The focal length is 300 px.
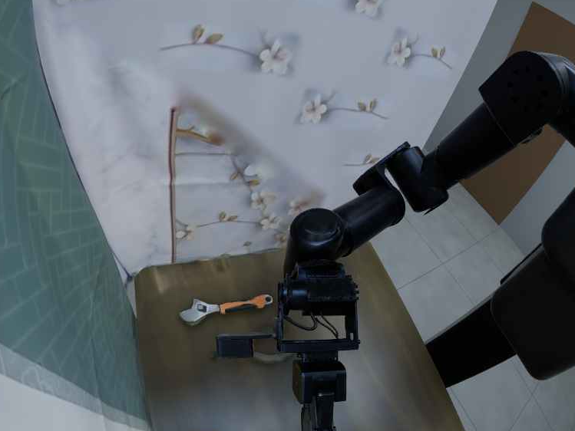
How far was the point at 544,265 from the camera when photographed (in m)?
0.278

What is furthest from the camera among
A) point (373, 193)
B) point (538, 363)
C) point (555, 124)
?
point (373, 193)

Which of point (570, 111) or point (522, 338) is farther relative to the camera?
point (522, 338)

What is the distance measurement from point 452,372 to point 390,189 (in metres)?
0.540

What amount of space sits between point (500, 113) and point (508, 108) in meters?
0.014

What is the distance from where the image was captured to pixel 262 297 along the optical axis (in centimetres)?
61.7

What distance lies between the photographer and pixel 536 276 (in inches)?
11.34

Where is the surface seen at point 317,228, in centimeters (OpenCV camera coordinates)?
(3.9, 1.7, 39.1)

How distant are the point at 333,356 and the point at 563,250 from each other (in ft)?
0.997

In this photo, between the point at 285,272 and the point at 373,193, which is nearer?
the point at 285,272

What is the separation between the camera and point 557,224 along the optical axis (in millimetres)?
247

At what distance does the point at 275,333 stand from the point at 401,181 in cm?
35.1

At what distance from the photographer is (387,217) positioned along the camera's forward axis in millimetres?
482

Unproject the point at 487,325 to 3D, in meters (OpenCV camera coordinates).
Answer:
(0.450, 0.247, 0.533)

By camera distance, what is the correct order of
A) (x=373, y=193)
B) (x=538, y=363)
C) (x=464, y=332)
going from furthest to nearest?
(x=464, y=332)
(x=373, y=193)
(x=538, y=363)

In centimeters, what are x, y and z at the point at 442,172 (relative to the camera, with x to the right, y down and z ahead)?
(26.8, -7.5, 46.5)

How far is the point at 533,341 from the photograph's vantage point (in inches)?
11.34

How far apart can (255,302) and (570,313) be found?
563 mm

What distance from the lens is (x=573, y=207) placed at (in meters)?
0.226

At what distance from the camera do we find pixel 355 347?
33.8cm

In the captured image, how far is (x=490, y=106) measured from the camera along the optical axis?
11.49 inches

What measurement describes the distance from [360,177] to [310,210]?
0.608 ft

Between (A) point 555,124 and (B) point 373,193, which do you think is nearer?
(A) point 555,124
